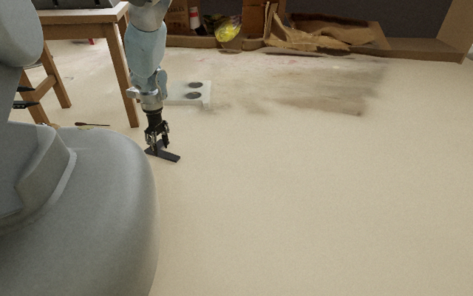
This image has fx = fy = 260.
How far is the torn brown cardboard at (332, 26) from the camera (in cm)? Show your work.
Physical size ≈ 92.9 cm
Edges: (265, 20), (382, 32)
Apparent size = √((382 - 265)² + (32 - 20)²) = 118 px
Distance from the camera = focal length × physical size / apparent size = 260 × 92.9 / 118 = 204.7 cm
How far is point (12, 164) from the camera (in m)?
0.406
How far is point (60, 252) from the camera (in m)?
0.394
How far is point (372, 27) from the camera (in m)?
2.029
